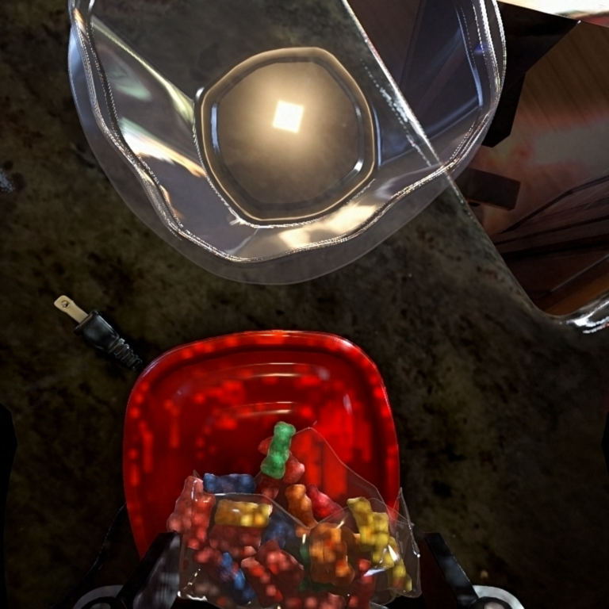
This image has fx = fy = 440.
Prompt: What's the left-right and up-down distance between where the gripper is pointing and the black power cable @ (103,341)? Report lengths in inches.
Response: left by 4.4 inches, up by 2.7 inches

Prompt: Should the TCP slide left or right to align with the green gummy candy @ (272,469)?
Response: left

Prompt: Break down the path from the hand to pixel (97,575) into its three gripper-frame parts. Report lengths in inches.
Response: left by 4.9 inches, down by 3.0 inches, forward by 3.7 inches

Prompt: Which side would I find pixel (35,71) on relative to my fingers, left or right?
Response: left

Prompt: What vertical offset, in the gripper frame, lies between pixel (35,71) and the gripper's approach axis? Report lengths in inches.
Response: up by 8.9 inches

